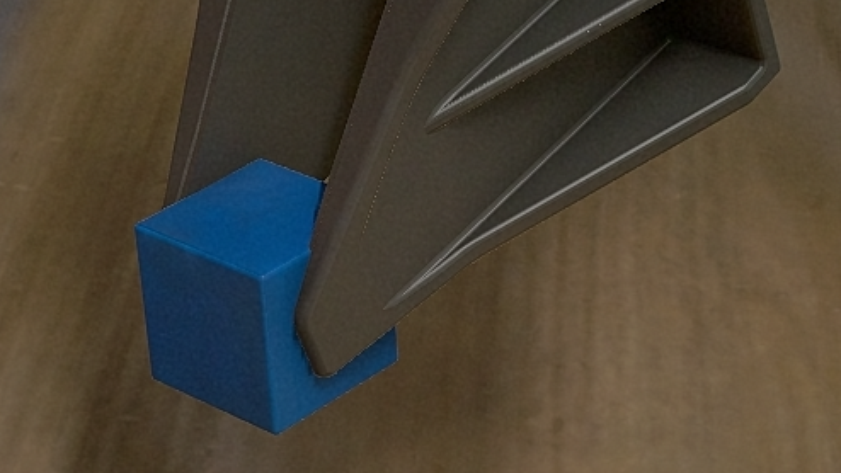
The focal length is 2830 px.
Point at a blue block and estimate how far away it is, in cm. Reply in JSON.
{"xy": [217, 308], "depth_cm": 38.2}
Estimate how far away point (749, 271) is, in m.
0.55
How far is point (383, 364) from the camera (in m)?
0.40
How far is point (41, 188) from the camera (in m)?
0.57
